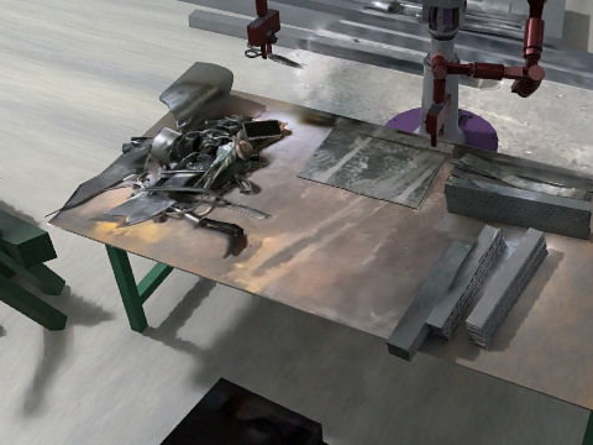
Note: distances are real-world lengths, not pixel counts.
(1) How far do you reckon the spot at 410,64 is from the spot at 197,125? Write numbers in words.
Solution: six feet
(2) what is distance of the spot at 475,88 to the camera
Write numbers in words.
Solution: fifteen feet
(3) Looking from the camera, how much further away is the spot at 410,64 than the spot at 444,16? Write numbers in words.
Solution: five feet
